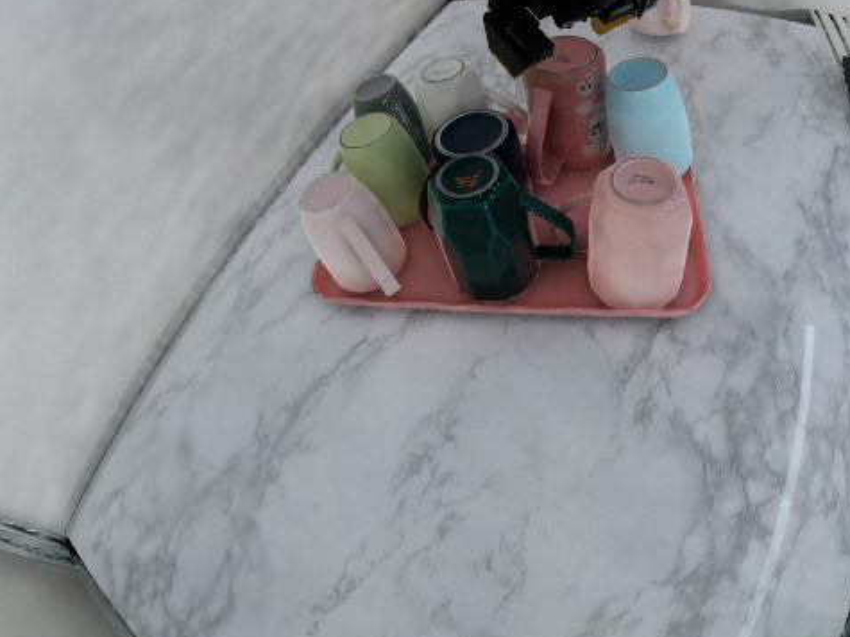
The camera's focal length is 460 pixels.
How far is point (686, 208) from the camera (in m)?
0.277
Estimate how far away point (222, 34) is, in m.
0.494
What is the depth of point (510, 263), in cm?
36.3
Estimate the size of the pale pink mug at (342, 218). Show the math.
Physical size ≈ 12.7 cm
Edge pixels: (317, 177), (390, 294)
Size in the image = √((390 − 317)² + (294 − 177)²) = 138 px
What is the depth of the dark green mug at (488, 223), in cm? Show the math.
Physical size ≈ 8.3 cm
Edge pixels: (444, 254), (531, 194)
Size in the image = √((531 − 444)² + (254 − 194)²) = 106 px
Distance from the camera = focal length × physical size / size in the image = 460 × 8.3 / 106 = 36.0 cm
